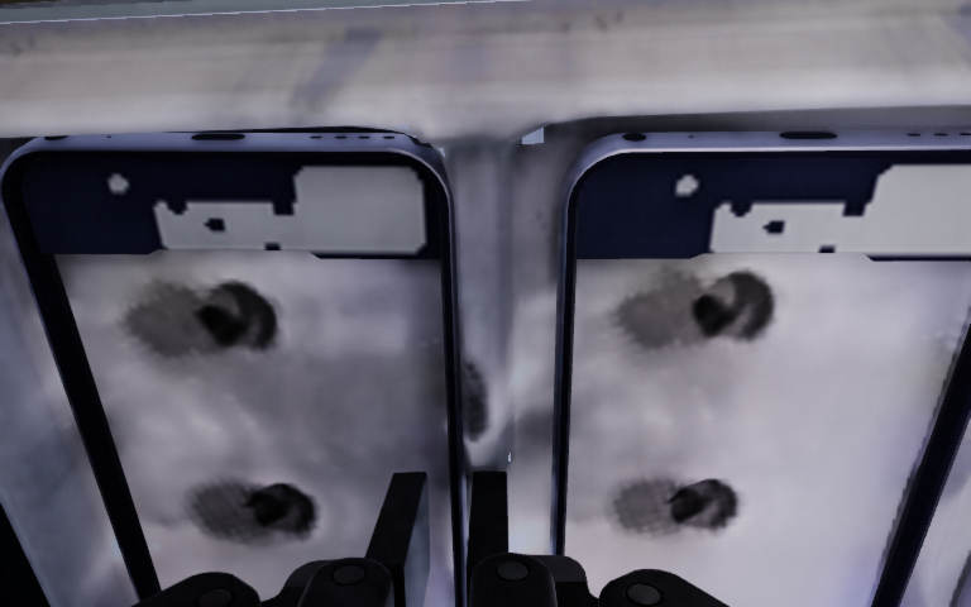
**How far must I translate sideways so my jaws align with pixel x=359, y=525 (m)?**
Left: 0.021 m

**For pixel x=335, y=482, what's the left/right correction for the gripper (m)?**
Left: 0.025 m

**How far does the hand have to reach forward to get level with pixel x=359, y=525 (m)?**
0.012 m

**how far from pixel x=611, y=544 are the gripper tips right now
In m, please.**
0.039 m

